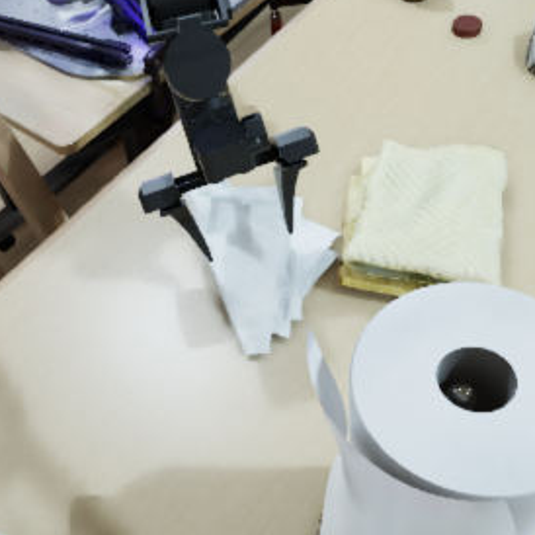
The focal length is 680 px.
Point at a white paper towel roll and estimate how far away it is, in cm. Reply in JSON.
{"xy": [422, 526], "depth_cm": 37.6}
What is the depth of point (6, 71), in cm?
105.5
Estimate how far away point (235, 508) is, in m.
0.647
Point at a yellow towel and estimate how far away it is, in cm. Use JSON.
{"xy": [428, 192], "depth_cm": 77.1}
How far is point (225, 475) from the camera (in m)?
0.666
